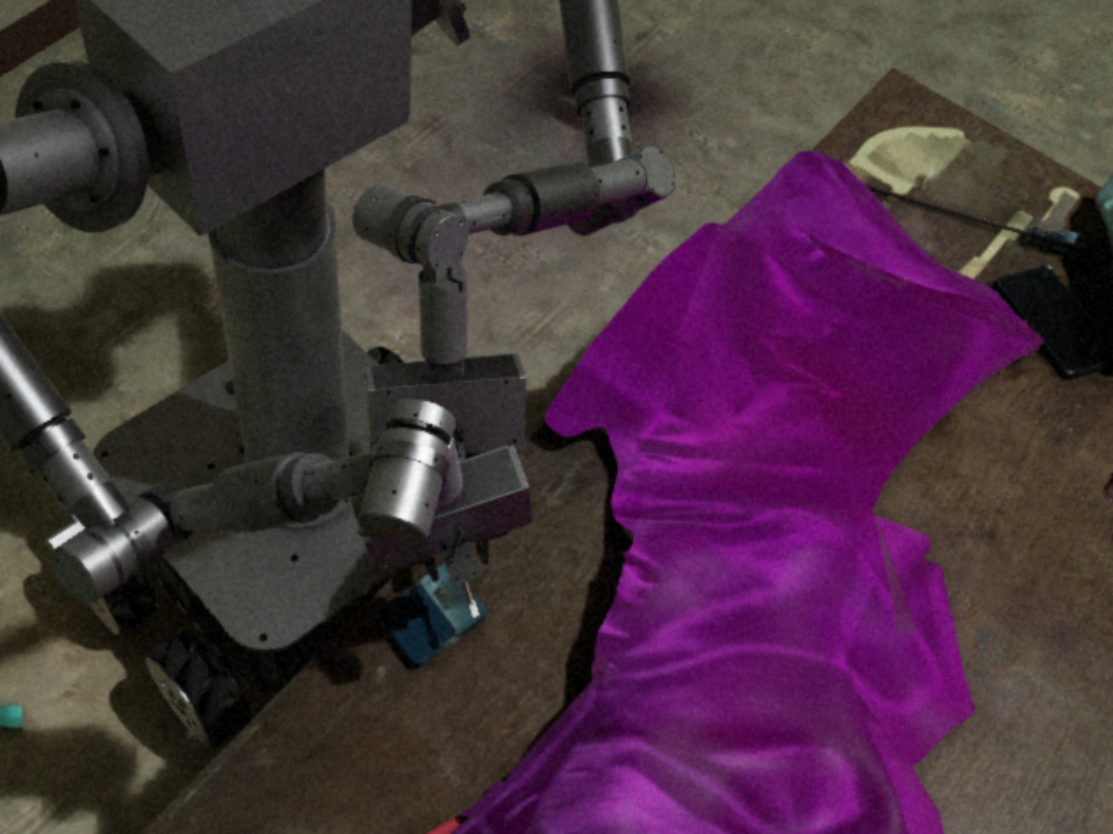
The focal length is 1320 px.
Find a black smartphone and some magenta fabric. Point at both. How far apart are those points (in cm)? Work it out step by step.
Black smartphone: pixel (1054, 311), depth ≈ 162.3 cm
Magenta fabric: pixel (763, 367), depth ≈ 154.8 cm
Gap in the image plane ≈ 38.3 cm
Depth gap = 162.3 - 154.8 = 7.5 cm
Distance = √(gap in the image plane² + depth gap²) = √(38.3² + 7.5²) = 39.0 cm
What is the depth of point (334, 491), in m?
1.04
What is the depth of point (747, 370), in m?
1.54
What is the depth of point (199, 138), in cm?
131.5
